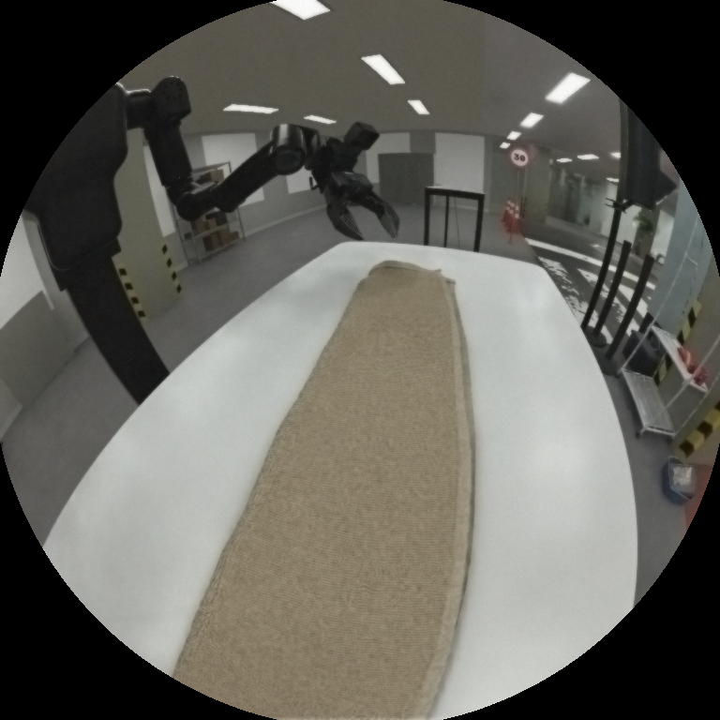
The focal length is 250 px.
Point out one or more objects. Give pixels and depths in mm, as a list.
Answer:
- long tan towel (377,588): 115 mm
- rack (639,388): 956 mm
- post (599,353): 1311 mm

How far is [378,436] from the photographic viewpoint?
205 mm

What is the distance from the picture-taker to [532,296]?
0.404 m

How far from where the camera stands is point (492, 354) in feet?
0.950

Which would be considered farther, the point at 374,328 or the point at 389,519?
the point at 374,328

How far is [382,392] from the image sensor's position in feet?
0.796

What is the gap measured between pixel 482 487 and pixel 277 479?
0.533ft

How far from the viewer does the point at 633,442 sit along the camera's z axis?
79.2 cm

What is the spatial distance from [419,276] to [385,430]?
1.120 ft

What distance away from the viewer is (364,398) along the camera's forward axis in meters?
0.239

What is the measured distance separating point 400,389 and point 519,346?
0.625ft

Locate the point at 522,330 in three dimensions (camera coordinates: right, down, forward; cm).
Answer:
(24.2, -4.4, 32.4)

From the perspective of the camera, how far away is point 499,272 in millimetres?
495

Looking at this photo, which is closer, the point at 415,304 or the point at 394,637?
the point at 394,637

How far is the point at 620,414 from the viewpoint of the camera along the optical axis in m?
0.950

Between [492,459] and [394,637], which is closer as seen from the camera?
[394,637]

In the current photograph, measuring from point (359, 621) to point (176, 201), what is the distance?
751 mm

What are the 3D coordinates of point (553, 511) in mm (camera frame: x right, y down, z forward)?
(158, 124, 139)
